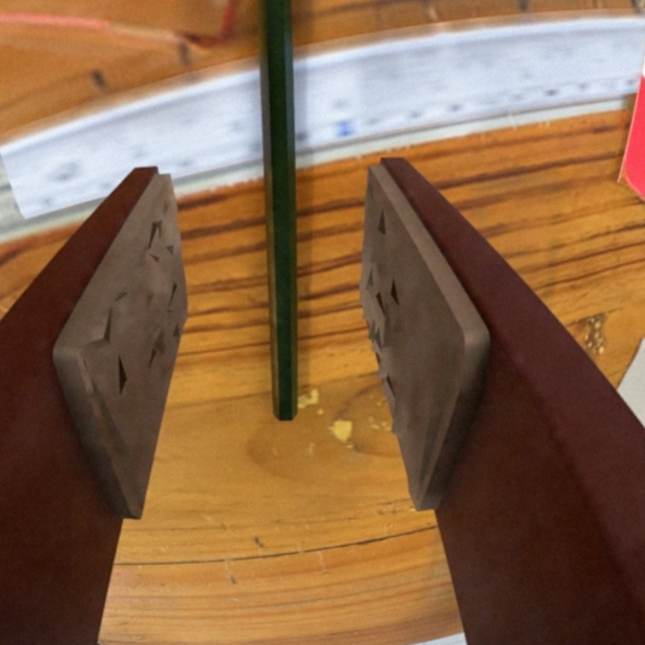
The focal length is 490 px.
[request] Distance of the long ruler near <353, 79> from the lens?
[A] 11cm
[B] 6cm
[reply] [A]
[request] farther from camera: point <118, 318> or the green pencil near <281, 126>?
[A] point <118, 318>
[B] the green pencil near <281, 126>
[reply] [B]
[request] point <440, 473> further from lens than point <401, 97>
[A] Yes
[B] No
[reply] [B]
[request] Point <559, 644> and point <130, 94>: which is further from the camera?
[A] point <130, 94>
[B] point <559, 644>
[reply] [A]
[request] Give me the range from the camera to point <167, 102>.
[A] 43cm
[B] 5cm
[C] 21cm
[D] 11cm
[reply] [D]
